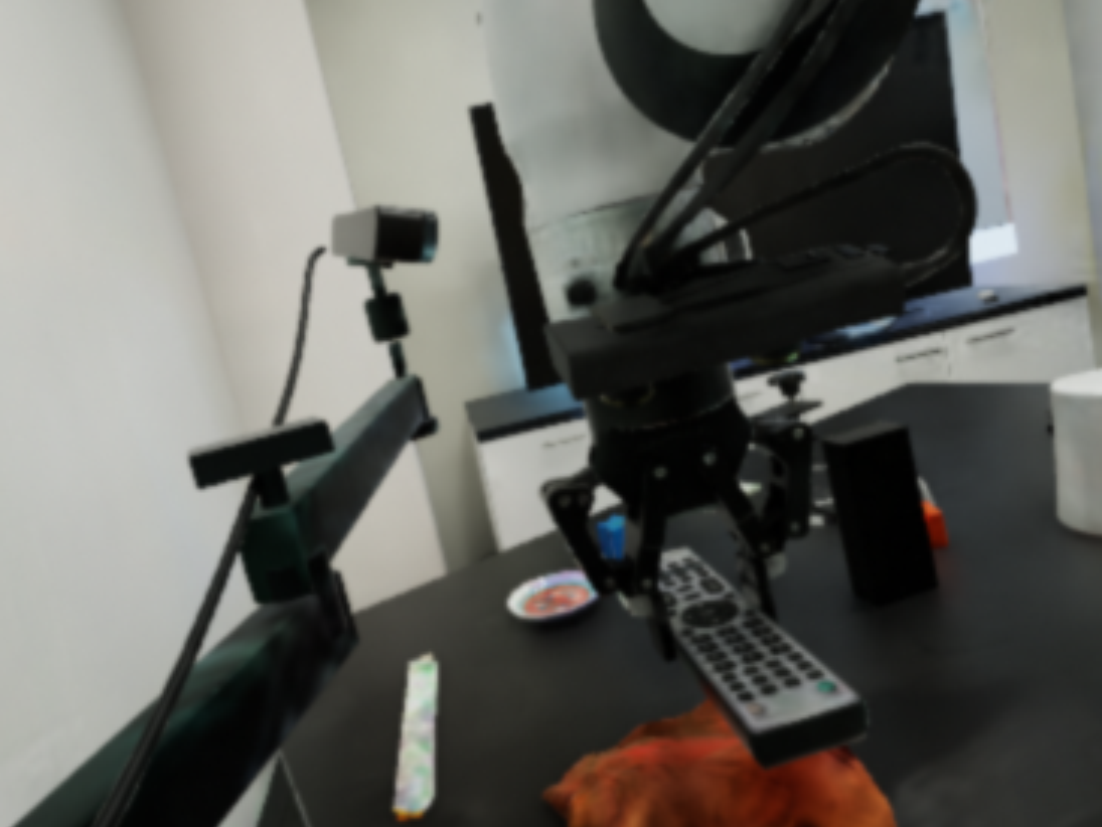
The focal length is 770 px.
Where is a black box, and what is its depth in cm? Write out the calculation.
Pixel: (889, 559)
Edges: (862, 425), (897, 600)
Size in the image = sqrt((897 - 862)^2 + (600 - 425)^2) = 178 px
Physical size: about 13.1 cm
Depth = focal length * physical size / size in the image = 770 * 13.1 / 178 = 56.7 cm
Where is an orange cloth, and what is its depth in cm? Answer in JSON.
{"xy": [671, 777], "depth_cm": 40.2}
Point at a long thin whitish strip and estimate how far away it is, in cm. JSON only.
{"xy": [418, 786], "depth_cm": 47.8}
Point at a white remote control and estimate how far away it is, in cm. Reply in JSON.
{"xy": [786, 677], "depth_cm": 32.8}
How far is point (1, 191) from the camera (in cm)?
124.0
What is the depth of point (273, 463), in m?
0.247
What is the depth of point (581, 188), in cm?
33.8
